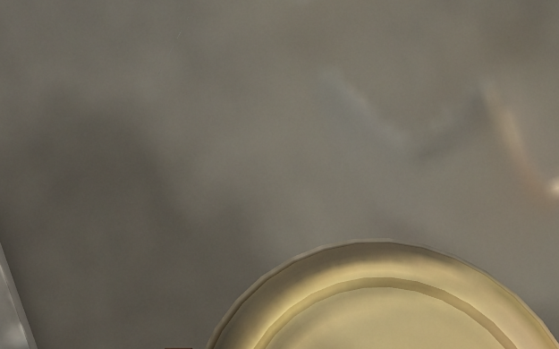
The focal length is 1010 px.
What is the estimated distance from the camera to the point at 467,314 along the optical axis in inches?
4.61

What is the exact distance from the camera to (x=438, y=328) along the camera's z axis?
117 mm

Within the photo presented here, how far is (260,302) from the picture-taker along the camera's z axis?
0.117 metres

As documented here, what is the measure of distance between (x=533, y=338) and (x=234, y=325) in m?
0.034

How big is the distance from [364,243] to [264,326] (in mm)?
15

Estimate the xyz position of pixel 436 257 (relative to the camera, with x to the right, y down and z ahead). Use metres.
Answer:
(0.019, 0.010, 0.118)

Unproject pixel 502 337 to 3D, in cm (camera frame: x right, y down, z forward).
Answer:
(2.6, 1.9, 11.5)

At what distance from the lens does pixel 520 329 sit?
0.378ft

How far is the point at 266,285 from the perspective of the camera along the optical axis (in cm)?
11.7

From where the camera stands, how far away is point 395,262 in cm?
11.8

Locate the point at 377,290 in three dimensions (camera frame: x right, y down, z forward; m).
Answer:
(0.012, 0.014, 0.118)

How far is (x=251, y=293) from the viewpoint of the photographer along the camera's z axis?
117mm

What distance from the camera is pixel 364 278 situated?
11.8cm

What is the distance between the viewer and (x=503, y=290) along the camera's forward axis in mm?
117
